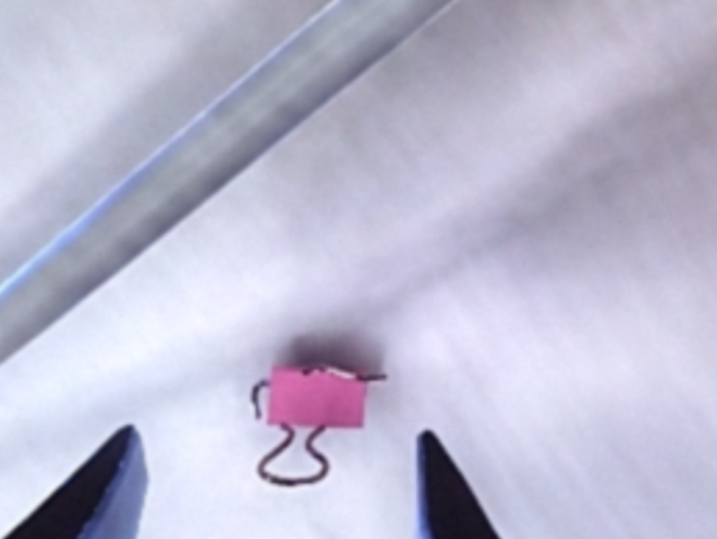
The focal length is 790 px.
In this picture, how far from the camera is pixel (504, 181)? Answer: 12 cm.
Estimate depth: pixel (679, 354). Answer: About 13 cm.
Please report the distance between the lens and the pink binder clip @ (332, 393). Answer: It's 13 cm away.
dist the pink binder clip @ (332, 393) to pixel (51, 279)? Answer: About 6 cm.
Tell me the distance from the camera to pixel (118, 109). Answer: Approximately 12 cm.
Along the viewing direction, how far away is pixel (51, 279)? Answer: It's roughly 9 cm from the lens.
Depth estimate for pixel (115, 73), please. Answer: 12 cm or so.
